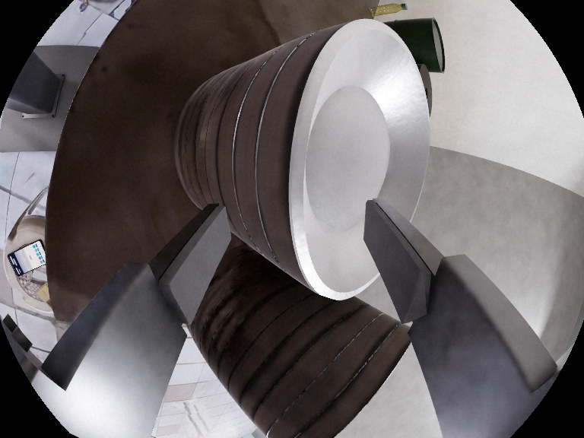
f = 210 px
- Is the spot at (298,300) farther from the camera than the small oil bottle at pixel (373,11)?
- no
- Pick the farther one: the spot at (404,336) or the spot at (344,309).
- the spot at (344,309)
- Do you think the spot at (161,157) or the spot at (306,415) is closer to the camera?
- the spot at (306,415)
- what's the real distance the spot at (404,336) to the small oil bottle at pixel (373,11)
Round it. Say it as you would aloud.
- seventy-nine centimetres
